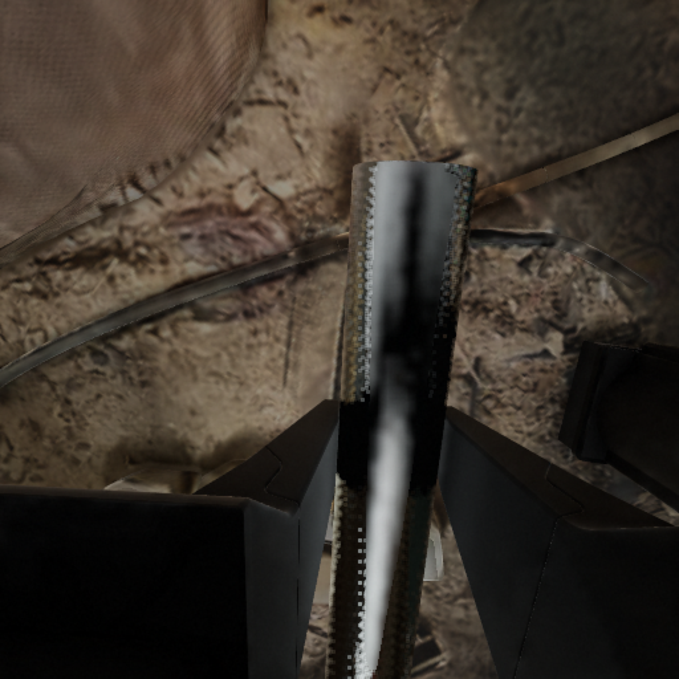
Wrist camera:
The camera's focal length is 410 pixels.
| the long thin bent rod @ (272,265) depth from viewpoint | 0.219 m. |
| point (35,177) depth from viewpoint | 0.168 m. |
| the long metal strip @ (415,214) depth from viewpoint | 0.073 m. |
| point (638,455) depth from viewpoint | 0.190 m. |
